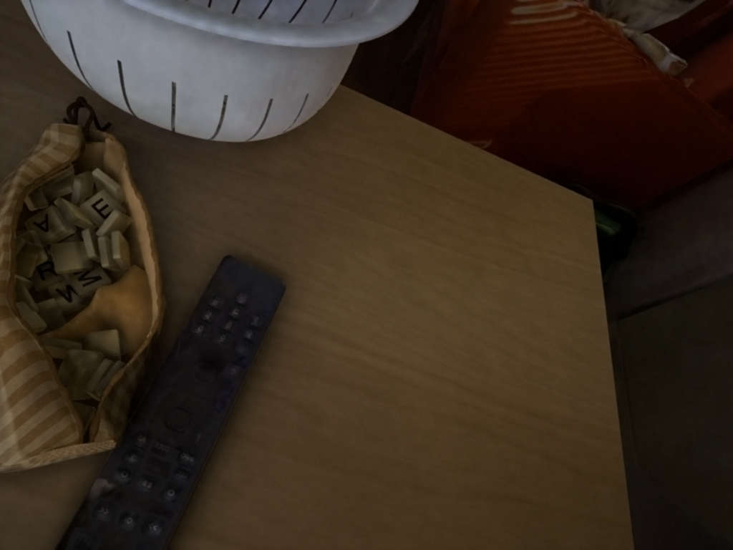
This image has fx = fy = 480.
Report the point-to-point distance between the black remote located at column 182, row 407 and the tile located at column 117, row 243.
Roughly 10.7 centimeters

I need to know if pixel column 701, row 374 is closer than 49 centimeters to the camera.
Nope

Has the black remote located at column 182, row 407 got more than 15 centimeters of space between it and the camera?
Yep

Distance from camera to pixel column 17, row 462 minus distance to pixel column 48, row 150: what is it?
Roughly -5.7 centimeters

